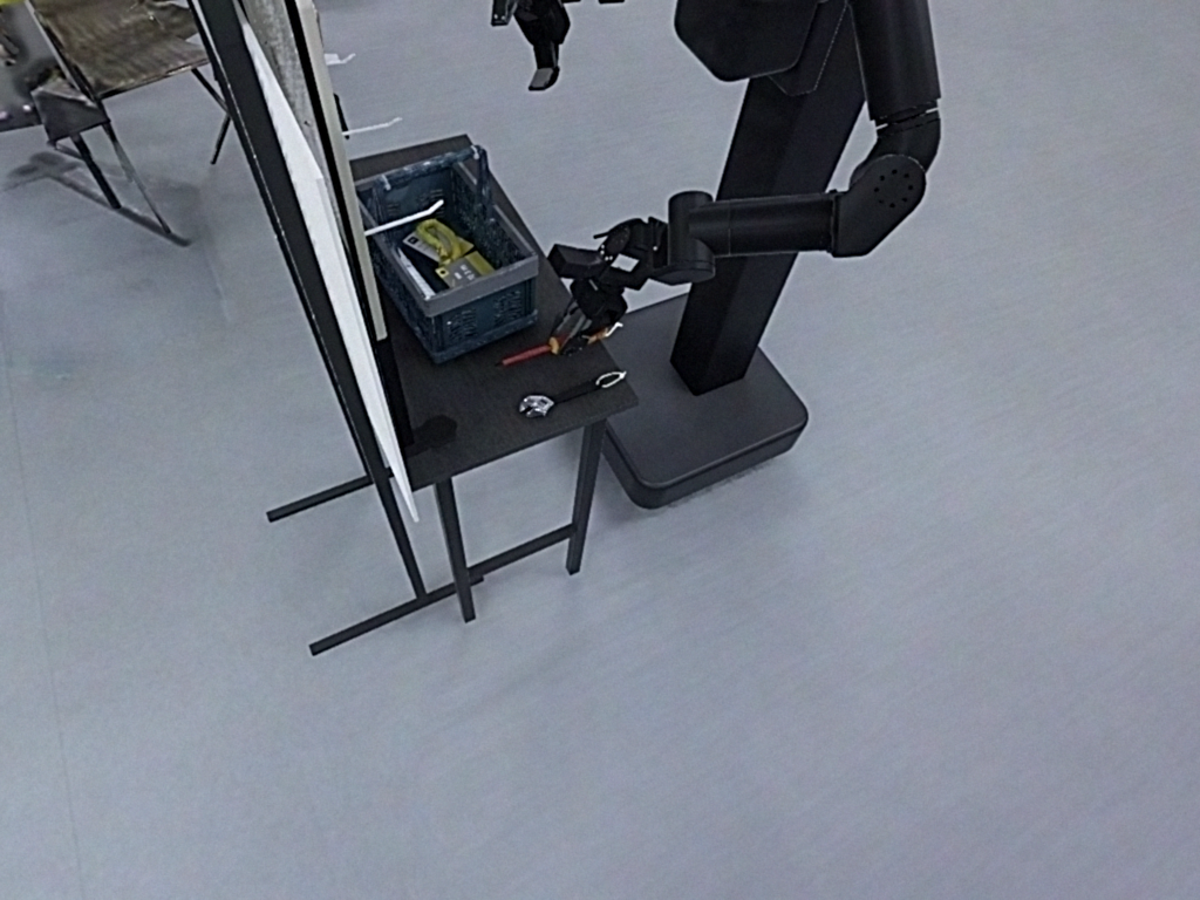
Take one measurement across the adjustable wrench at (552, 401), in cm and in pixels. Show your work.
Real size ≈ 14.1 cm
Endpoints: (520, 411), (601, 388)
Size in the image = √((601 − 520)² + (411 − 388)²) = 84 px
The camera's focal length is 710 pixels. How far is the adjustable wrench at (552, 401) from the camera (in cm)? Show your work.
Distance from the camera = focal length × real size ÷ size in the image = 710 × 14.1 ÷ 84 = 119.2 cm
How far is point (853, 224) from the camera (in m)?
0.892
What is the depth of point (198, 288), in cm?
231.7
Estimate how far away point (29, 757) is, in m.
1.576
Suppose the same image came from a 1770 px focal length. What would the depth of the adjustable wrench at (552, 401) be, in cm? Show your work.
Distance from the camera = focal length × real size ÷ size in the image = 1770 × 14.1 ÷ 84 = 297.1 cm
